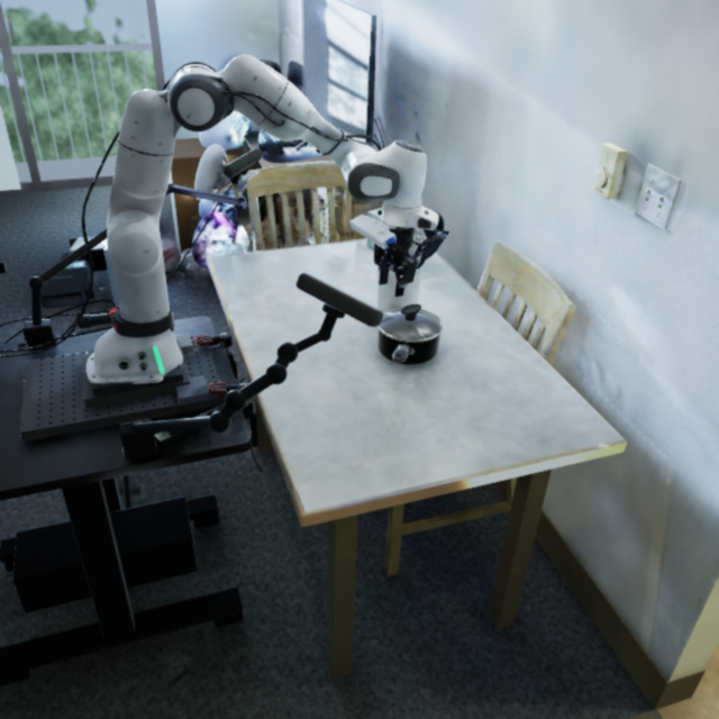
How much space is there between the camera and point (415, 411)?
164.2cm

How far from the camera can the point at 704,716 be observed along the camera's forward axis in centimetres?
183.1

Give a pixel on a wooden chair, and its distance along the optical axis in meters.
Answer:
(544, 290), 1.921 meters

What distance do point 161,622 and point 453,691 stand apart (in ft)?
2.66

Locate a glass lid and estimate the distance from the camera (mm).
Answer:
[404, 321], 1792 mm

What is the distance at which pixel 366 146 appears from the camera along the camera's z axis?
1591 mm

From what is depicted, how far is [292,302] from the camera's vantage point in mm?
2060

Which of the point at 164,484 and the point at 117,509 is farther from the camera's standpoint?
the point at 164,484

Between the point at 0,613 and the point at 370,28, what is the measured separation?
228.9 centimetres

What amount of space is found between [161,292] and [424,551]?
1.22 metres

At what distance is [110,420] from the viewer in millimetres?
1594

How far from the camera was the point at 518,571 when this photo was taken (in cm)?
189.4

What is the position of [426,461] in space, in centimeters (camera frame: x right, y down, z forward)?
(14.3, 21.8, 149.9)

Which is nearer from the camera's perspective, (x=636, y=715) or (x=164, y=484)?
(x=636, y=715)

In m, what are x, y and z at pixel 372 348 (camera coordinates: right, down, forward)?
(0.034, -0.028, 1.864)

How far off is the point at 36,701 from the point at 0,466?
738 millimetres

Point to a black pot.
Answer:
[402,348]

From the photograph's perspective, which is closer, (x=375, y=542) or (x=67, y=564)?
(x=67, y=564)

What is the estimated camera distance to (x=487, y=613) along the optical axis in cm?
207.1

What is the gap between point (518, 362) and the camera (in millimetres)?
1831
